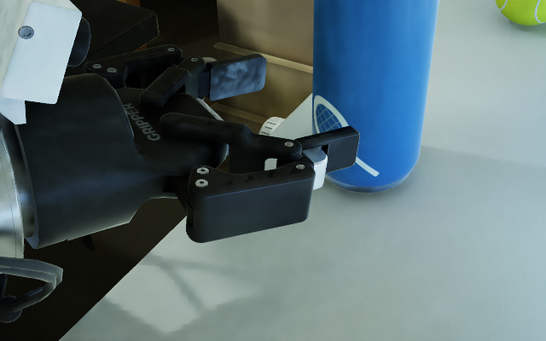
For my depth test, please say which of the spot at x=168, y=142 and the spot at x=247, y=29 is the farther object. the spot at x=247, y=29
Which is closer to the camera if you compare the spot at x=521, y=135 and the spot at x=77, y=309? the spot at x=521, y=135
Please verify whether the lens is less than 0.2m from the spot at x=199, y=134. no
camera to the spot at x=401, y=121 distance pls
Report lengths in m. 0.438m
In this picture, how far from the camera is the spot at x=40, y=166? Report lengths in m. 0.300m
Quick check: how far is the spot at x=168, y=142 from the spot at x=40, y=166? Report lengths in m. 0.064m
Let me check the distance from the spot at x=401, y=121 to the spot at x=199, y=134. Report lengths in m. 0.147m
